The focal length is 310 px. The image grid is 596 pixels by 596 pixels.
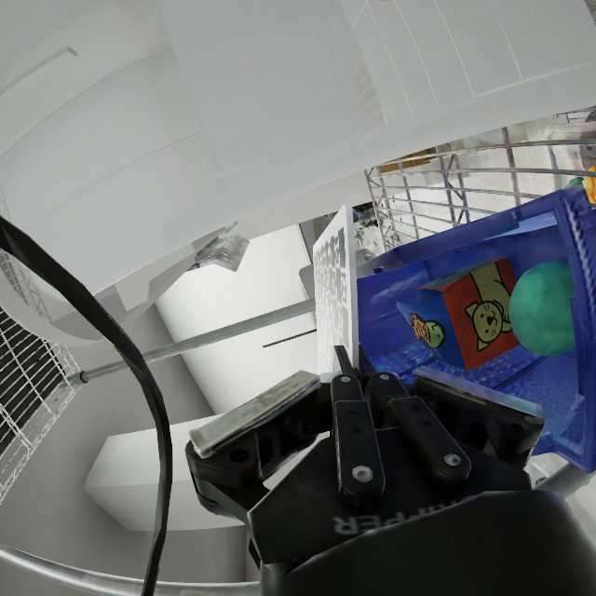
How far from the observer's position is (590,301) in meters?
0.084

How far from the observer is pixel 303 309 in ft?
1.961

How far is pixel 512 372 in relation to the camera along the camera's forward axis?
21.0cm

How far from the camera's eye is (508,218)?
12.0 centimetres

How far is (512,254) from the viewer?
0.218m

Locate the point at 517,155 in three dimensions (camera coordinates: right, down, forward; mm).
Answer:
(800, -522, 828)

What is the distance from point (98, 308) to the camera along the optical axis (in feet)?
0.216

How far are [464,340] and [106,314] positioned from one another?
0.776 feet

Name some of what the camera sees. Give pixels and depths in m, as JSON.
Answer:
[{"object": "cube", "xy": [470, 331], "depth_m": 0.215}]

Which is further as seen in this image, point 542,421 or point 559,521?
point 542,421

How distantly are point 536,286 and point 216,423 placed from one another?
0.182m

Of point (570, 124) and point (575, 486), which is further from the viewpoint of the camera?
point (570, 124)

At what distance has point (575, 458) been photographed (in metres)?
0.097

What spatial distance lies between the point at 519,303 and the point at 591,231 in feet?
0.267

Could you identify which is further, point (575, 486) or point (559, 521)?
point (575, 486)

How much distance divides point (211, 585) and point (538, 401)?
0.272 meters

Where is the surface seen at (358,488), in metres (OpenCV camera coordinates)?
(0.014, 0.045, 0.062)

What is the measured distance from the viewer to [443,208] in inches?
60.74
